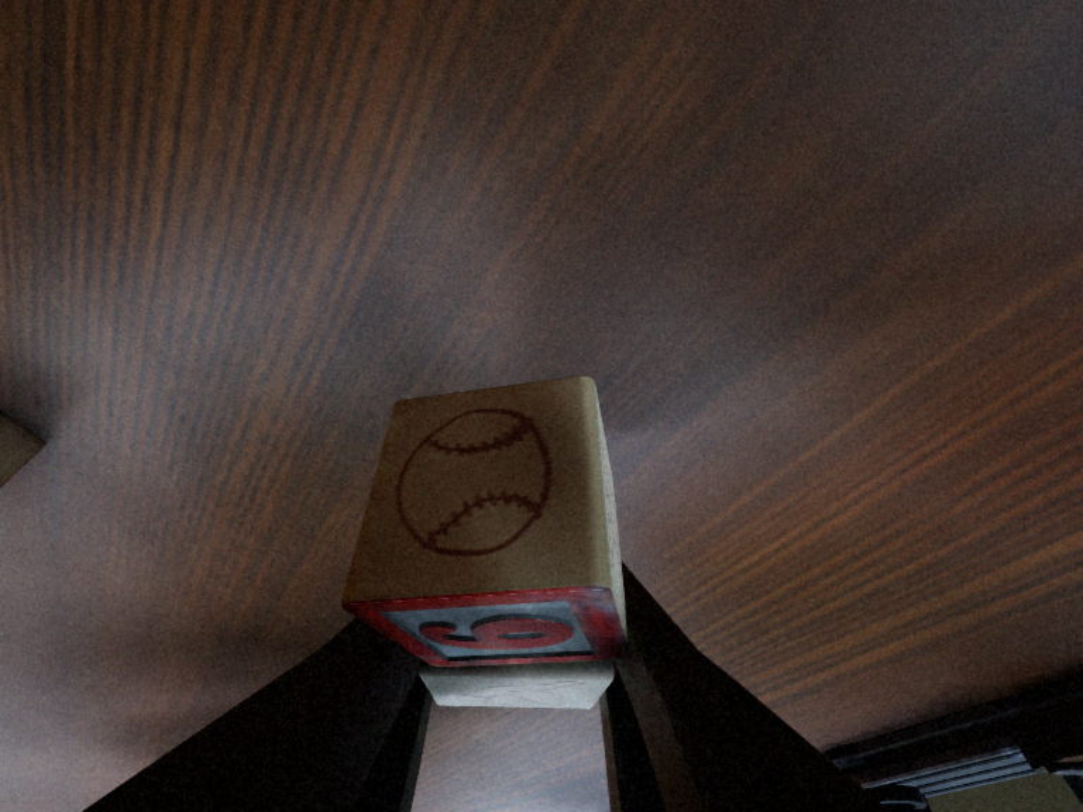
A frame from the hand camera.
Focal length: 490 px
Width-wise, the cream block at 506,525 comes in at 31 mm.
